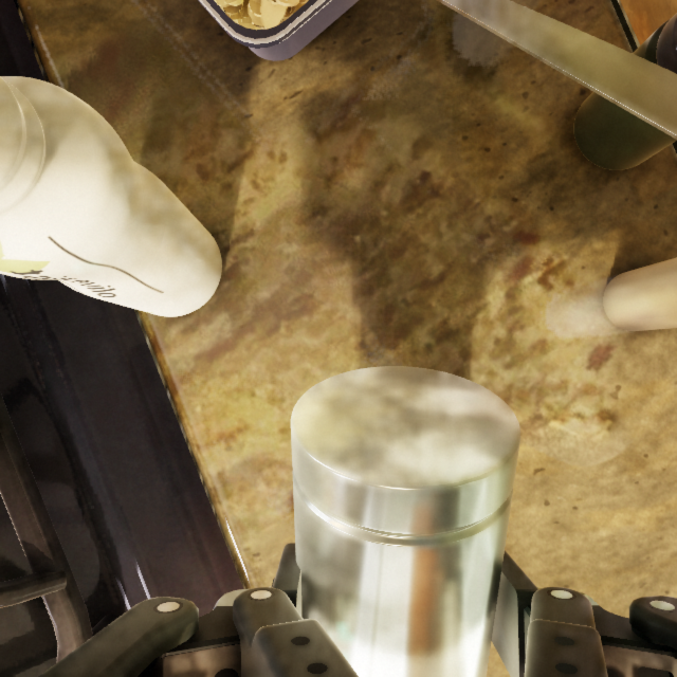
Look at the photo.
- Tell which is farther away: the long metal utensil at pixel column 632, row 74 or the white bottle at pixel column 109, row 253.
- the long metal utensil
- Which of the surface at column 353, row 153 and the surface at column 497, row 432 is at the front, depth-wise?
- the surface at column 497, row 432
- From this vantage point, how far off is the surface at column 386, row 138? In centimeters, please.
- 30.7 cm
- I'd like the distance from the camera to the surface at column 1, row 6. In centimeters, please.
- 30.1 cm
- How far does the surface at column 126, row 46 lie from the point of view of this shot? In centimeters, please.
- 30.7 cm
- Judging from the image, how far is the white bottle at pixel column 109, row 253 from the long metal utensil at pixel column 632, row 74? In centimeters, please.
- 18.3 cm
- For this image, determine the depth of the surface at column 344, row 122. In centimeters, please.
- 30.7 cm
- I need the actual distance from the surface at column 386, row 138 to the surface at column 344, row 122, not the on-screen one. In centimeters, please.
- 2.4 cm
